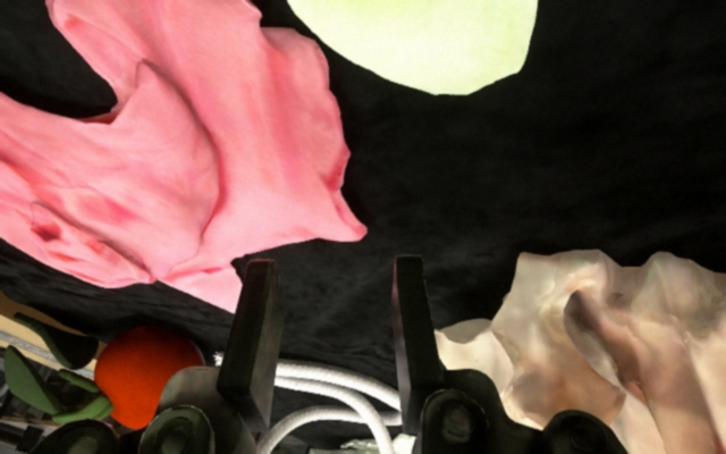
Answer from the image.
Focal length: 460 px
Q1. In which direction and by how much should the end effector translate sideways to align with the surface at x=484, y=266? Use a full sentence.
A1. The off-center distance of the surface at x=484, y=266 from the gripper centerline is 62 mm to the right.

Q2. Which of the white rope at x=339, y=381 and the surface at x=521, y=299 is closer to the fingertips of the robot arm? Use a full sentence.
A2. If you compare the white rope at x=339, y=381 and the surface at x=521, y=299, the one nearest the gripper jaws is the surface at x=521, y=299.

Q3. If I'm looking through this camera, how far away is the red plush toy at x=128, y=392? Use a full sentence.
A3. Relative to the camera, the red plush toy sits at a depth of 312 mm.

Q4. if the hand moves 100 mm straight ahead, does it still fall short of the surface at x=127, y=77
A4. no

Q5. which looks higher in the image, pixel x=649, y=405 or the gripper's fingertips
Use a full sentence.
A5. In the image, the gripper's fingertips appear higher than pixel x=649, y=405.

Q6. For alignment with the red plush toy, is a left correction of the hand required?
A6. yes

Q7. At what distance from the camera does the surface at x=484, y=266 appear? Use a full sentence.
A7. The surface at x=484, y=266 has a depth from the camera of 208 mm.

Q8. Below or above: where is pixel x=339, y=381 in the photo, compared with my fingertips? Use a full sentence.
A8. In the photo, pixel x=339, y=381 is below the fingertips.

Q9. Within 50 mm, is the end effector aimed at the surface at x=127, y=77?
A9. no

